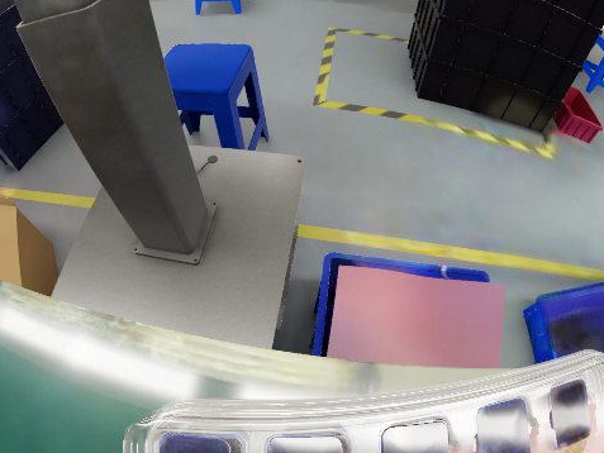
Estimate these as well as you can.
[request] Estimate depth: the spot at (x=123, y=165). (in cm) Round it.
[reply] 50cm.
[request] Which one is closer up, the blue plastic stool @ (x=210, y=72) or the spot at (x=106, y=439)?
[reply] The spot at (x=106, y=439) is the nearer one.
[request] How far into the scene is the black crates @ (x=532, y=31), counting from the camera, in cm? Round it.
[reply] About 111cm from the camera.
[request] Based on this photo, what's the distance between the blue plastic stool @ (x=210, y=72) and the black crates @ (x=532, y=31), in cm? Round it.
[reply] Approximately 137cm.
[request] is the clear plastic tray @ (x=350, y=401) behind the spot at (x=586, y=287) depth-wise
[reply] no
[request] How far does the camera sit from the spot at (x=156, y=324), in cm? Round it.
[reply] The camera is 67cm from the spot at (x=156, y=324).
